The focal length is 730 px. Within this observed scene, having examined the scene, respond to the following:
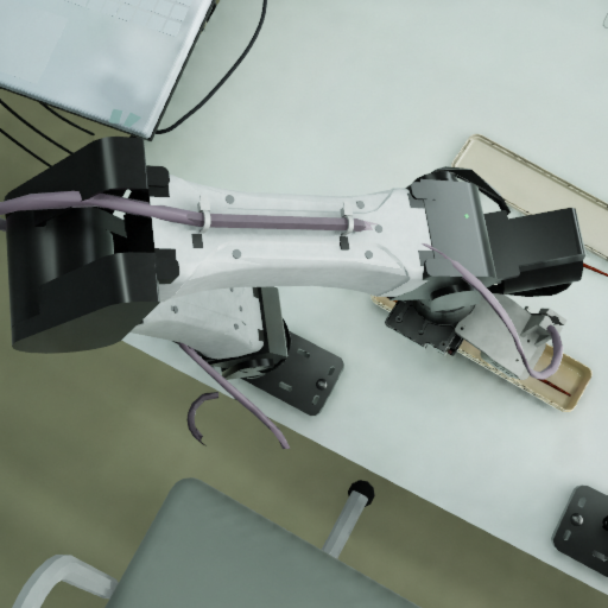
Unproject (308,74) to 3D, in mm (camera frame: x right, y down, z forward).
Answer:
(5, -270, 858)

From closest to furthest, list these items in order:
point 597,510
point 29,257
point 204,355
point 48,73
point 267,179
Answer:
point 29,257
point 204,355
point 597,510
point 48,73
point 267,179

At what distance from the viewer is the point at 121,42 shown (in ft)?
2.499

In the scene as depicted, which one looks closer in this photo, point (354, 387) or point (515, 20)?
point (354, 387)

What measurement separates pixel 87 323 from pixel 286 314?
1.375 feet

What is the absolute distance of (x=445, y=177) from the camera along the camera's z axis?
498mm

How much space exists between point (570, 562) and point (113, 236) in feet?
1.798

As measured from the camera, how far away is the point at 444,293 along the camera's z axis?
0.481 m

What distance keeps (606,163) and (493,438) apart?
324 millimetres

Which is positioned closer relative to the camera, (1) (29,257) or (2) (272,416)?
(1) (29,257)

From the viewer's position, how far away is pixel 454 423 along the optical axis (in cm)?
75.6

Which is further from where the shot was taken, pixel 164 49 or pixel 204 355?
pixel 164 49

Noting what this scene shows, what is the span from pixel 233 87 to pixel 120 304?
0.564m

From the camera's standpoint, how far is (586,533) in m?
0.710

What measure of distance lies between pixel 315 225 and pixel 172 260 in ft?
0.282

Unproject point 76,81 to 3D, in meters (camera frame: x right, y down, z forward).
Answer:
(-0.237, -0.232, 0.760)

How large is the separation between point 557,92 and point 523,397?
0.345 m

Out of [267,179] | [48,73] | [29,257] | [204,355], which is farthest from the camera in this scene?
[267,179]

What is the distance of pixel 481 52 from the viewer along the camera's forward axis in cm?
83.8

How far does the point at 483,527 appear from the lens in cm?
73.1

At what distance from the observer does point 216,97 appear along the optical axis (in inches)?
34.07

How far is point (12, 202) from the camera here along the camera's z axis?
1.300ft

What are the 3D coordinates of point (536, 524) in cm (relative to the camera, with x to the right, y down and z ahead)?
(23.1, 21.9, 72.6)
